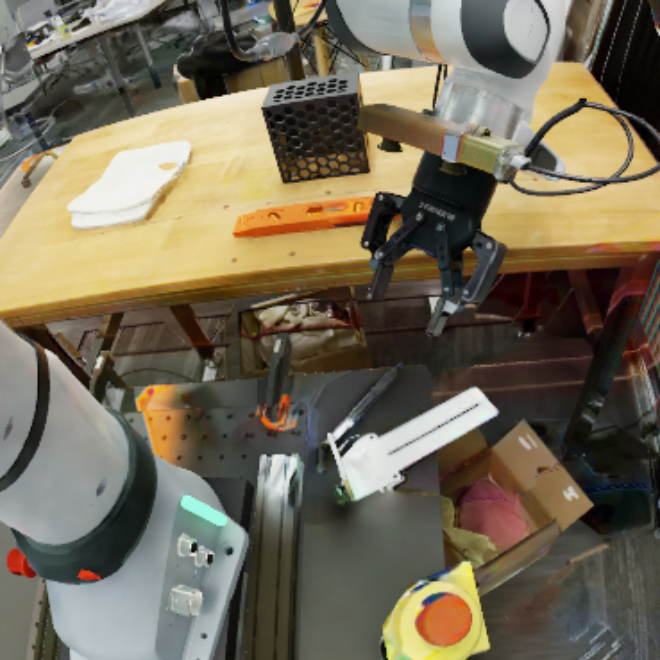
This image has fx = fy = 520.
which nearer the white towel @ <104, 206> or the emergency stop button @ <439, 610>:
The emergency stop button
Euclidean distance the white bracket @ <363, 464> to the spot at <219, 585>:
18.6 cm
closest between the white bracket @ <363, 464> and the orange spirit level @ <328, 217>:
The white bracket
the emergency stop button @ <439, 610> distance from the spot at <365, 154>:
60.7 cm
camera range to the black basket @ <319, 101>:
66.2 cm
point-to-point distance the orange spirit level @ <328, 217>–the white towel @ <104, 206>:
42.4 cm
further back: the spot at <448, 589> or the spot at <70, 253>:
The spot at <70, 253>
